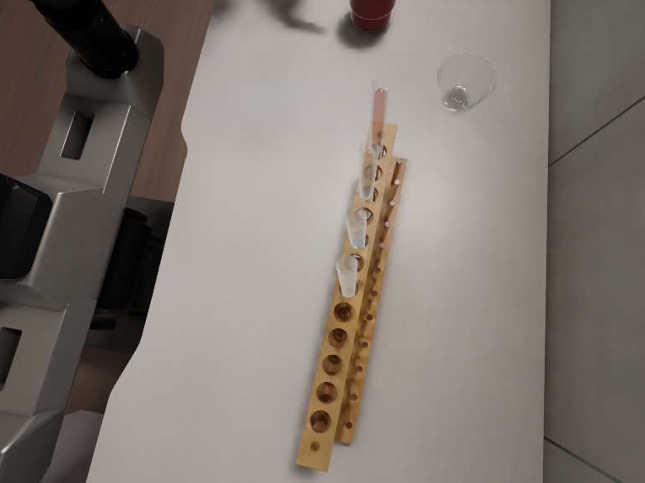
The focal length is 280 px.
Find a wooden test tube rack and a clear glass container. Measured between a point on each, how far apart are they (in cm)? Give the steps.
Wooden test tube rack: at (342, 406), depth ≈ 36.2 cm
Clear glass container: at (464, 91), depth ≈ 44.7 cm
Offset across the image ≈ 51.0 cm
Depth offset = 44.7 - 36.2 = 8.5 cm
Straight-line distance = sqrt(offset across the image^2 + depth offset^2) = sqrt(51.0^2 + 8.5^2) = 51.7 cm
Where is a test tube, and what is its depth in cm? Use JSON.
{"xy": [378, 129], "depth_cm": 29.6}
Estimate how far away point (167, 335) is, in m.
0.40
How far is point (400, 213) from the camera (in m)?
0.42
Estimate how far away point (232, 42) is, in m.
0.49
